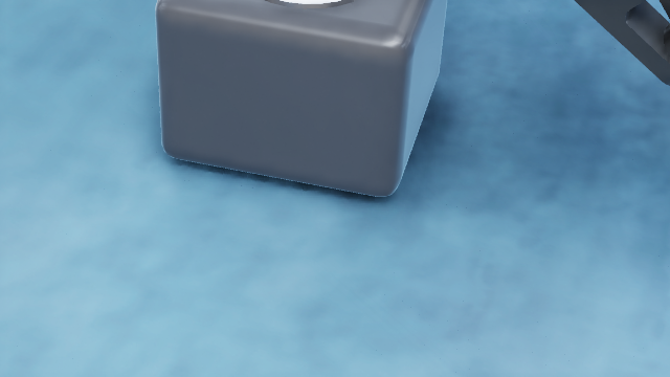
How far into the scene is the spot at (350, 96), counting from the camera? Tell me briefly.
The spot at (350, 96) is at a depth of 42.0 cm.
Which lies at a shorter distance from the camera: the spot at (542, 92) or the spot at (364, 364)? Use a full sentence.
The nearer to the camera, of the spot at (542, 92) and the spot at (364, 364), is the spot at (364, 364).
What's the distance from my viewpoint to the spot at (484, 307)? Use a full sentence.
From where the picture was taken, the spot at (484, 307) is about 42.4 cm away.
how far is the spot at (350, 96) from the spot at (364, 364) in real life
Use a full sentence.
Measured in 3D, the distance from the spot at (364, 364) to the spot at (350, 96) is 6.7 cm.
Is the spot at (551, 281) less than 22 cm out from the lens? (Y/N)
N.
Distance of the spot at (281, 237) from the lens? Use a full sentence.
The distance from the camera to the spot at (281, 237) is 43.7 cm.
